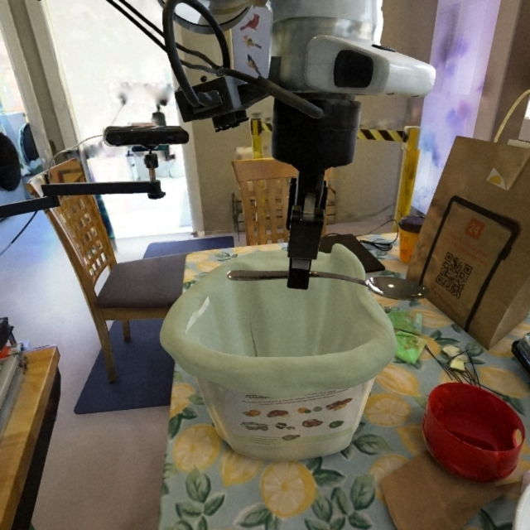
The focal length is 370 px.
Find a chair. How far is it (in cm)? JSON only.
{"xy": [254, 167], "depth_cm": 151.5}
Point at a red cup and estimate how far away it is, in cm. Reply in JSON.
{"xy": [465, 411], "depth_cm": 57.2}
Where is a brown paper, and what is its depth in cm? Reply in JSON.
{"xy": [411, 503], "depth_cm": 46.9}
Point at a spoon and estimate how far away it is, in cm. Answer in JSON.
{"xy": [421, 291], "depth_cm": 38.2}
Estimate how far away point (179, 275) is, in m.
1.639
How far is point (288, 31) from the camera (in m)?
0.270
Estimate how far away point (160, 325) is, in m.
2.095
